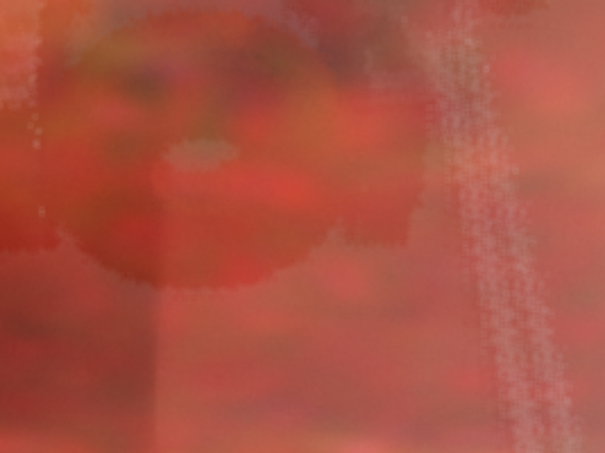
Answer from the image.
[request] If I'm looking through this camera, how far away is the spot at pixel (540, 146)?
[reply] 124 mm.
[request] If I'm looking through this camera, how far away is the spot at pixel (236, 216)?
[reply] 127 mm.
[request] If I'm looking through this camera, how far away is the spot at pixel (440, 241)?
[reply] 130 mm.
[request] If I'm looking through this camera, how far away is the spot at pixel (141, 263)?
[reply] 130 mm.
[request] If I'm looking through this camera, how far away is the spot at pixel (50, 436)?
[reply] 142 mm.
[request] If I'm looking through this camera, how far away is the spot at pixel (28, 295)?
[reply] 131 mm.
